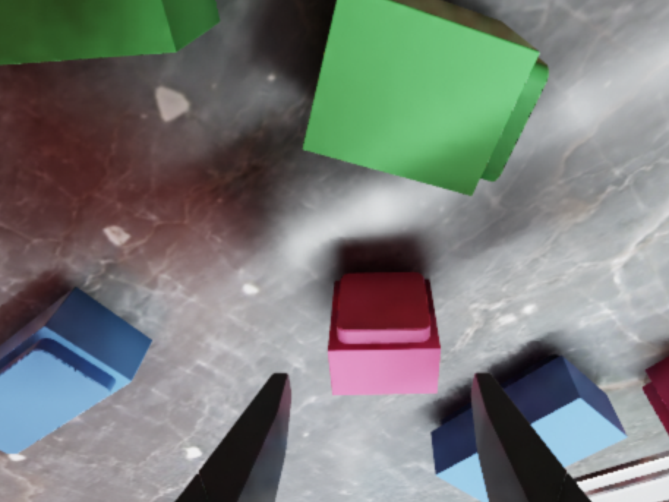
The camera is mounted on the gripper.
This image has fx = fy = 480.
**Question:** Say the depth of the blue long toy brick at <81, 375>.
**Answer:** ~15.7 cm.

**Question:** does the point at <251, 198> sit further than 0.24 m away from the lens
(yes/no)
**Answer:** No.

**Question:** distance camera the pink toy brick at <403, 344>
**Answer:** ~13.3 cm.

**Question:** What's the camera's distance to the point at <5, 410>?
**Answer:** ~16.9 cm.

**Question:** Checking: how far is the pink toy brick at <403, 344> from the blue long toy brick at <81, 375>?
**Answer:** ~10.1 cm.

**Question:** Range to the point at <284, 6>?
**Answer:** ~11.4 cm.

